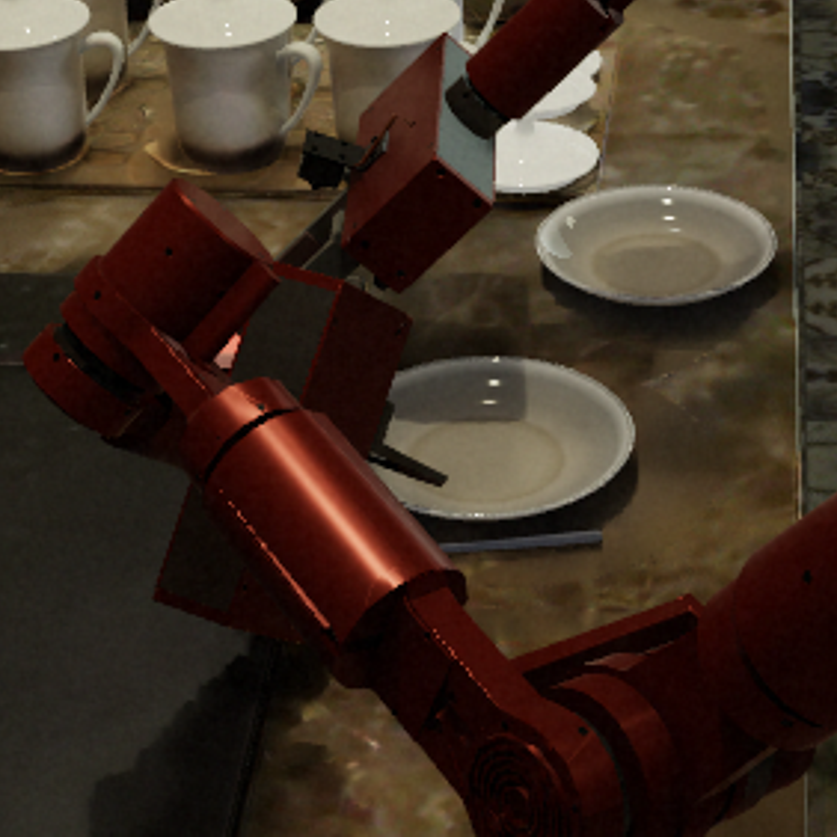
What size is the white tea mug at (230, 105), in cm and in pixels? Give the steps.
Real size ≈ 9.3 cm
Opposite edges: (172, 111), (311, 97)
Size in pixels = √((311 - 172)² + (111 - 97)²) = 140 px
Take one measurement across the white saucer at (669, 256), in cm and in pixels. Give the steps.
Real size ≈ 14.7 cm
Opposite edges: (537, 244), (777, 244)
Size in pixels = 777 - 537 = 240 px
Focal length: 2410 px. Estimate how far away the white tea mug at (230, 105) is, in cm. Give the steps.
Depth = focal length · real size / size in pixels = 2410 · 9.3 / 140 = 160.1 cm
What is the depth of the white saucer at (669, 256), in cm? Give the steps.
Depth = focal length · real size / size in pixels = 2410 · 14.7 / 240 = 147.6 cm
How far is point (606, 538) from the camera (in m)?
1.243
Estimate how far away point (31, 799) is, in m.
1.072
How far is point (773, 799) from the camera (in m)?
1.065
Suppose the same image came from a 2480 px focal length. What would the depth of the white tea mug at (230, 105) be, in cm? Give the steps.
Depth = focal length · real size / size in pixels = 2480 · 9.3 / 140 = 164.7 cm
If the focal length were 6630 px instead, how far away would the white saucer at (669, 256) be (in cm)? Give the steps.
Depth = focal length · real size / size in pixels = 6630 · 14.7 / 240 = 406.1 cm
